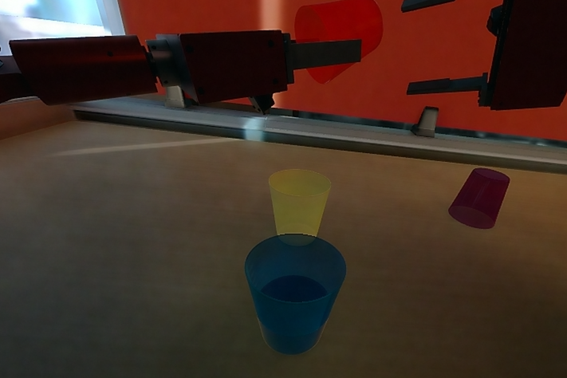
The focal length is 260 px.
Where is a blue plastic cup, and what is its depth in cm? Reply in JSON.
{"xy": [293, 316], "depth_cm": 18.1}
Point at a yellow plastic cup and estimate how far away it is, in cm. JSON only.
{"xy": [287, 187], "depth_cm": 36.3}
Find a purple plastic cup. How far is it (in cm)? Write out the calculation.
Location: (482, 184)
Edge pixels: (468, 225), (488, 169)
Apparent size = √((488 - 468)² + (225 - 169)²) = 59 px
True size ≈ 10.0 cm
Depth = focal length × true size / apparent size = 260 × 10.0 / 59 = 44.1 cm
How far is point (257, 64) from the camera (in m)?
0.203
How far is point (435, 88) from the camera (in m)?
0.359
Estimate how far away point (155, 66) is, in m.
0.226
